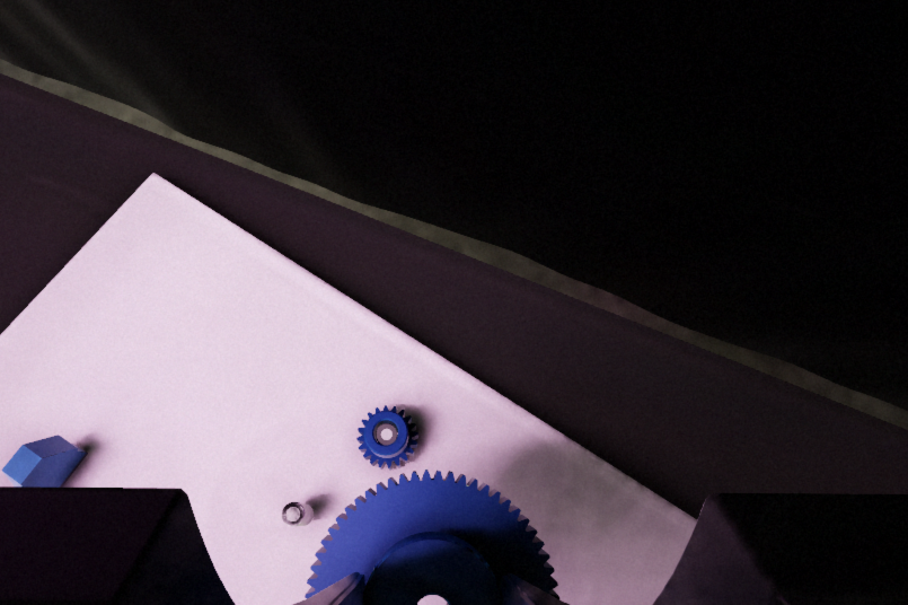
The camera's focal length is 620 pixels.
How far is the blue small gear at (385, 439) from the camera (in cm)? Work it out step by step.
True size ≈ 2.2 cm
Opposite edges: (366, 459), (410, 415)
Apparent size = √((410 - 366)² + (459 - 415)²) = 62 px
Depth = focal length · true size / apparent size = 620 · 2.2 / 62 = 22.0 cm
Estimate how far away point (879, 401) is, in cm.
100.6
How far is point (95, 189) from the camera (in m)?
0.281
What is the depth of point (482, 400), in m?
0.240
